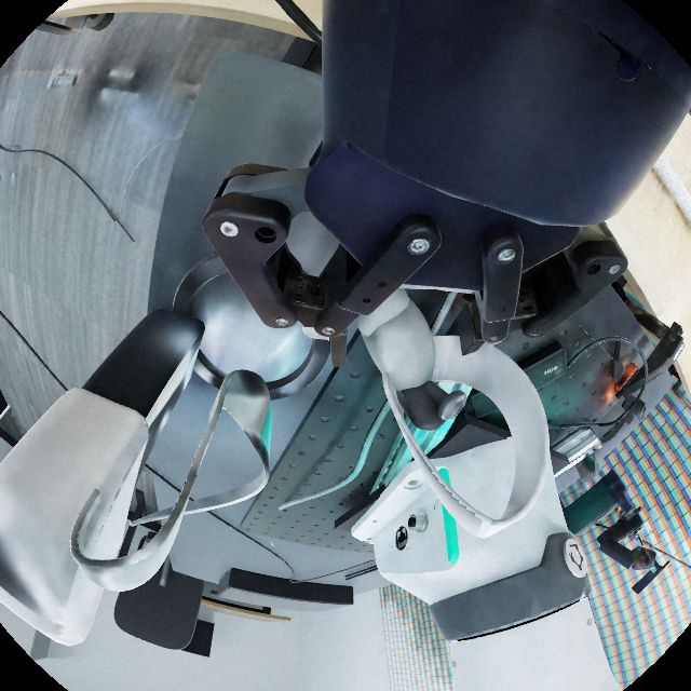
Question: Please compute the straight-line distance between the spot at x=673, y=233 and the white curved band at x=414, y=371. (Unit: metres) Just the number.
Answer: 0.296

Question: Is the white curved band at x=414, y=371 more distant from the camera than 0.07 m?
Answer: Yes

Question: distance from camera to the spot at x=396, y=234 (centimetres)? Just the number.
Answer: 7.3

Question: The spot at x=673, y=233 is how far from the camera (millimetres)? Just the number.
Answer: 150

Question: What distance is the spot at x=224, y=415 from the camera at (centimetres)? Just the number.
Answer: 24.6

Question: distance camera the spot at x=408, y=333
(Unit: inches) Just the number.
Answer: 5.7

